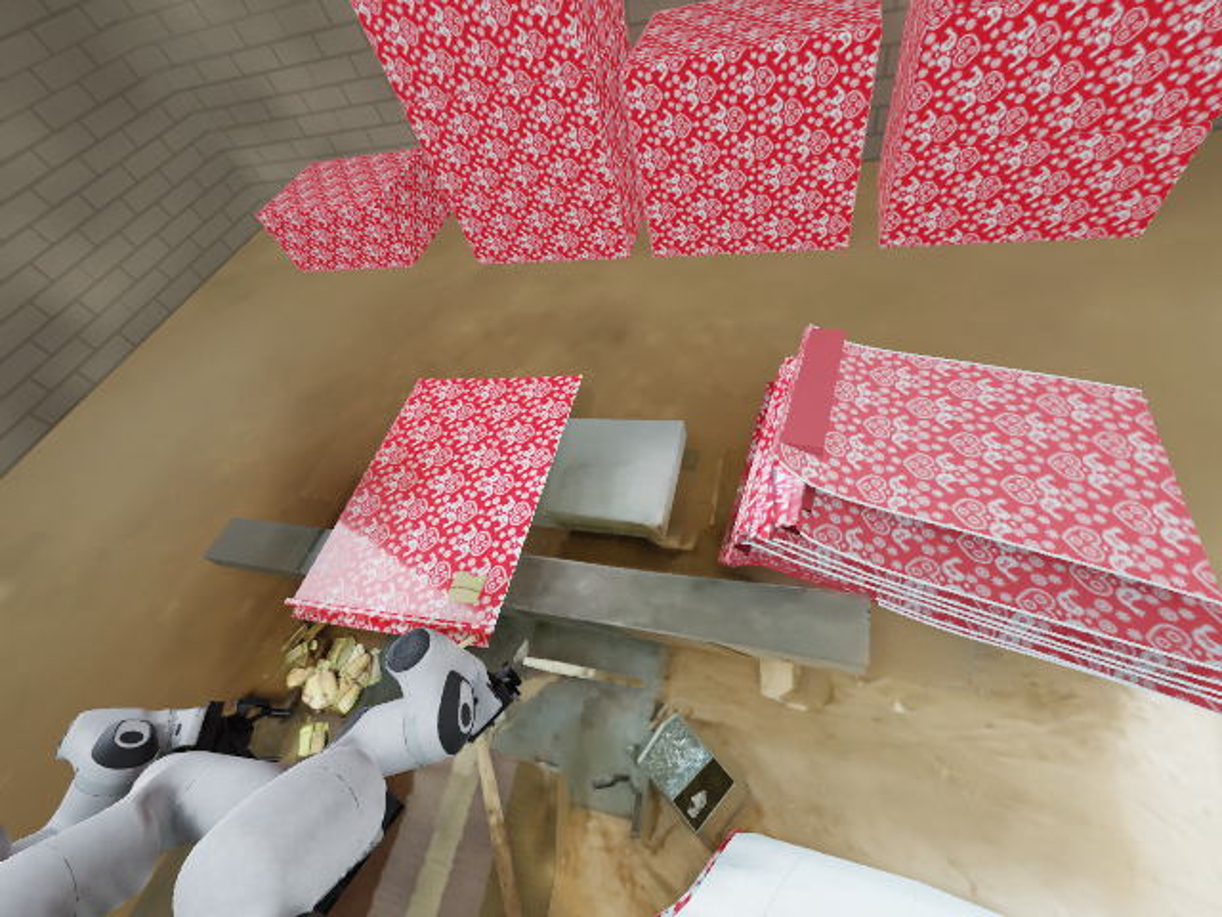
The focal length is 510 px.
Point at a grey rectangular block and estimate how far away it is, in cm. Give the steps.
Pixel: (594, 472)
Opposite edges: (550, 467), (677, 480)
Span in the image = √((677 − 550)² + (480 − 467)²) = 128 px
Real span ≈ 33.0 cm
Distance = focal length × real span / span in the image = 510 × 33.0 / 128 = 131.5 cm
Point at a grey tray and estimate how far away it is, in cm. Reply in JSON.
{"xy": [718, 786], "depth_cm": 92.3}
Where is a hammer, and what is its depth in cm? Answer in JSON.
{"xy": [493, 795], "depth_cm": 97.7}
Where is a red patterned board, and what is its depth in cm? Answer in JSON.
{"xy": [464, 440], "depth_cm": 145.6}
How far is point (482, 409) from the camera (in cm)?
151.8
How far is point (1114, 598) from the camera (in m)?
0.76
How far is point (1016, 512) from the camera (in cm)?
84.9
